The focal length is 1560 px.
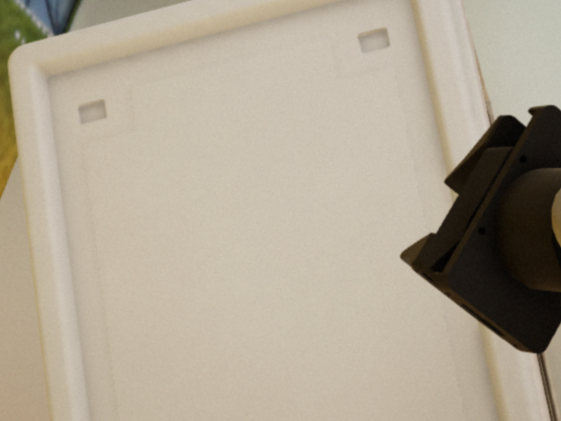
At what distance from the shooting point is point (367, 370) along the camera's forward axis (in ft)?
3.29

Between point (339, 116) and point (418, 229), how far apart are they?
97 millimetres

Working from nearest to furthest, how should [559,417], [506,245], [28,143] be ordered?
[506,245] → [28,143] → [559,417]

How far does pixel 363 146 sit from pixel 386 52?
6.8 centimetres

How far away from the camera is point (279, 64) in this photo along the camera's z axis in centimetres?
107.5

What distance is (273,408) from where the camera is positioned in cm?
101.1

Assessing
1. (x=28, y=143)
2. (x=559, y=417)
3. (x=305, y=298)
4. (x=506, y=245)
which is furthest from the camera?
(x=559, y=417)

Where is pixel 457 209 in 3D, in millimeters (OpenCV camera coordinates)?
(83, 0, 736)

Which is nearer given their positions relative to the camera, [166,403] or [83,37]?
[166,403]

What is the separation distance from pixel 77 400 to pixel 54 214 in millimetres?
132

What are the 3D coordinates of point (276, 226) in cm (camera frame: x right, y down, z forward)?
(-0.3, 1.0, 104.4)

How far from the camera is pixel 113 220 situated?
1.07 metres

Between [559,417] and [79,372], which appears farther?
[559,417]

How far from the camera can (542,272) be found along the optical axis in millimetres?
695

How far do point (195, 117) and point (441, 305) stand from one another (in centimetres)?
21.8

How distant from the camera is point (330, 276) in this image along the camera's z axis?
102.6 cm

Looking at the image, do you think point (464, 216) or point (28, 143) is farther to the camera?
point (28, 143)

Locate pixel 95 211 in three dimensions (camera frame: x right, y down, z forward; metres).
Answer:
(-0.128, 0.000, 1.079)

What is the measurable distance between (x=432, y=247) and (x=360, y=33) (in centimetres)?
36.3

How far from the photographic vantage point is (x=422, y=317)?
100.4cm

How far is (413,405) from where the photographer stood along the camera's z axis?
3.248 ft

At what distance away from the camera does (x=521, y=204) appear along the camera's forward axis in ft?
2.30

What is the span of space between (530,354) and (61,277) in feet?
1.05
